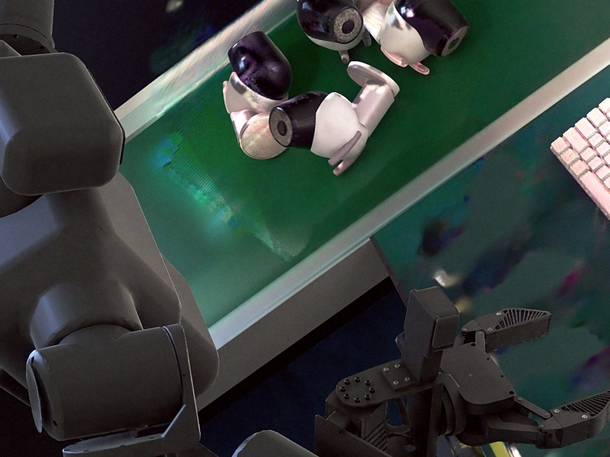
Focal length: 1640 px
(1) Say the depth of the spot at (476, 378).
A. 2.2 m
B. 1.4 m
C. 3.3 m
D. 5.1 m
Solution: B.
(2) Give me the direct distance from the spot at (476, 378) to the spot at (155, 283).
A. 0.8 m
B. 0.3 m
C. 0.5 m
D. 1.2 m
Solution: B.
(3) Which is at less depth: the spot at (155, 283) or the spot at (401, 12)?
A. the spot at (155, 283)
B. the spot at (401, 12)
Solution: A.
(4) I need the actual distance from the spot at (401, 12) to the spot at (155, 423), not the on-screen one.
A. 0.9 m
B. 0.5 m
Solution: A.
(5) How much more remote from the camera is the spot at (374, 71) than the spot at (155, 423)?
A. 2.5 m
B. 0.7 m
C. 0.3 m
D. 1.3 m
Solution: B.
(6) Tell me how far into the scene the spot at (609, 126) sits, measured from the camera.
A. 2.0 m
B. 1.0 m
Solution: A.
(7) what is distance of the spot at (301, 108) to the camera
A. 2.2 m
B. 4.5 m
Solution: A.
